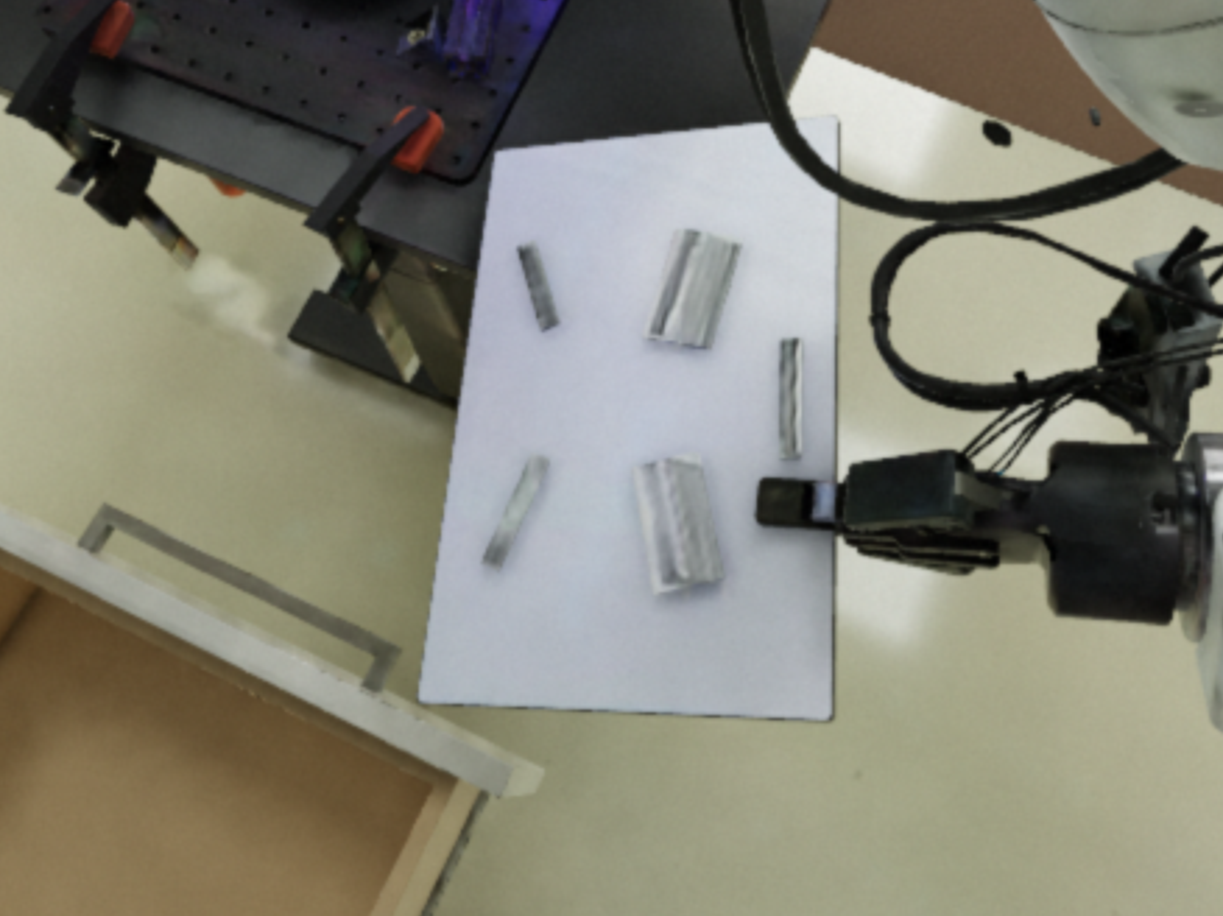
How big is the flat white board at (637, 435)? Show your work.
True span ~ 29.7 cm
Edges: (625, 714), (650, 134)
Span in pixels = sqrt((650 - 625)**2 + (714 - 134)**2) = 581 px
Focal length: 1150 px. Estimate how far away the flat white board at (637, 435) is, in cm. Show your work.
Distance from the camera = focal length * true span / span in pixels = 1150 * 29.7 / 581 = 58.8 cm
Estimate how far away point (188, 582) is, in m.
1.34
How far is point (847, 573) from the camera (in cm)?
136.1
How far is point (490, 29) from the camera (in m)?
0.69
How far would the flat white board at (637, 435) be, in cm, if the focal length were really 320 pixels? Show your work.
Distance from the camera = focal length * true span / span in pixels = 320 * 29.7 / 581 = 16.4 cm
